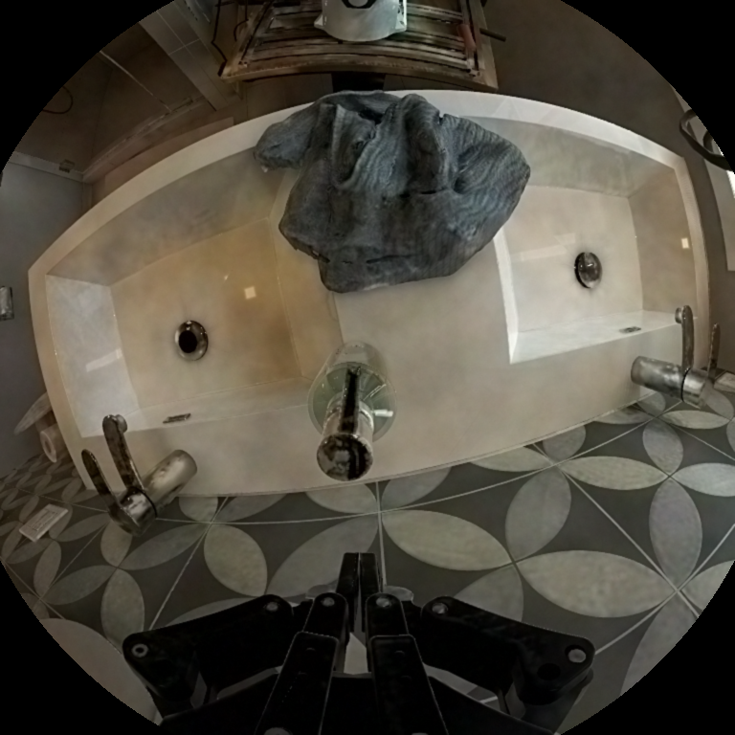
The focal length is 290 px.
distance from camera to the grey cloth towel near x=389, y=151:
20.7 cm
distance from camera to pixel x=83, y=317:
35.7 cm
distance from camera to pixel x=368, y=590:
8.3 cm
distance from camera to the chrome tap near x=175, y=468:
30.8 cm
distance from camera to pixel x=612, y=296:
42.7 cm
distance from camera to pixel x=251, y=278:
41.5 cm
